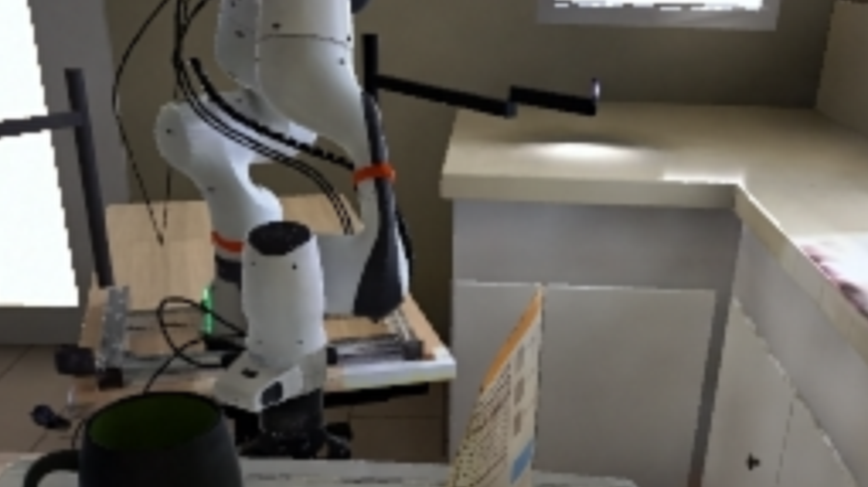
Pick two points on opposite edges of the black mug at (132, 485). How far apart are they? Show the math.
Real size ~ 13.8 cm
Edges: (23, 485), (245, 485)
Apparent size = 245 - 23 = 222 px
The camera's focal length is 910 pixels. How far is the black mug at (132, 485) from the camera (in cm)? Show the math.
Depth = focal length * real size / apparent size = 910 * 13.8 / 222 = 56.6 cm
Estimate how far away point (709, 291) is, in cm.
231.8
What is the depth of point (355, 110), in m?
1.04
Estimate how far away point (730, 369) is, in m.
2.27
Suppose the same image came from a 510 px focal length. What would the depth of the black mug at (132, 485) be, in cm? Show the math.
Depth = focal length * real size / apparent size = 510 * 13.8 / 222 = 31.7 cm
